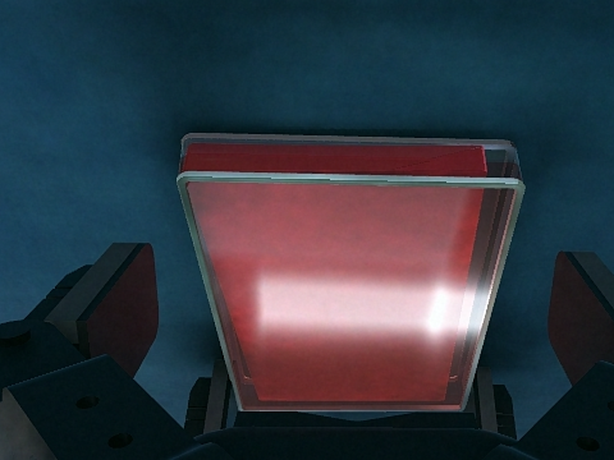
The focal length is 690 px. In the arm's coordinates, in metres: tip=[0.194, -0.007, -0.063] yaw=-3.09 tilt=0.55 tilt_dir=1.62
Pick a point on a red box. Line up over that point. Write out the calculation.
Red box: at (409, 148)
Going straight down, the gripper lands at: (357, 234)
Offset right in the picture ≈ 0.011 m
Offset up in the picture ≈ 0.019 m
Picture right, in the arm's axes = (cos(yaw), sin(yaw)) = (cos(-3.09), sin(-3.09)) = (-0.999, -0.052)
Picture up, in the arm's axes = (-sin(yaw), cos(yaw)) = (0.052, -0.999)
Move = offset right · picture right + offset up · picture up = 0.011 · (-0.999, -0.052) + 0.019 · (0.052, -0.999) = (-0.010, -0.020) m
New position = tip + move = (0.194, -0.007) + (-0.010, -0.020) = (0.184, -0.027) m
Length of the move = √((-0.010)² + (-0.020)²) = 0.022 m
Lined up already (within 0.02 m)? 0.022 ≥ 0.02, so no
